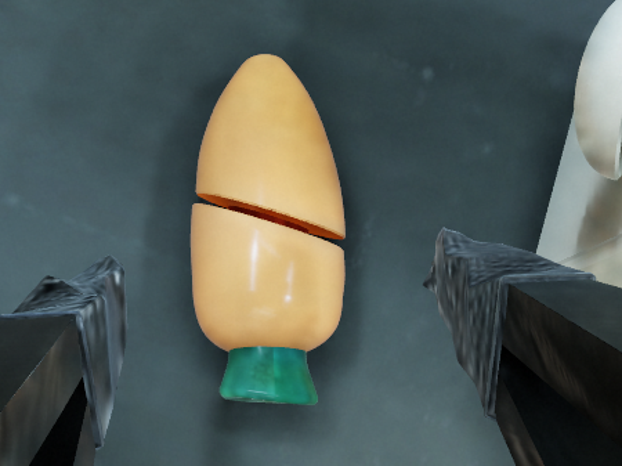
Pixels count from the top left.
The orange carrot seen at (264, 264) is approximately 3 cm in width.
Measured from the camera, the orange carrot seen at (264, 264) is 18 cm away.
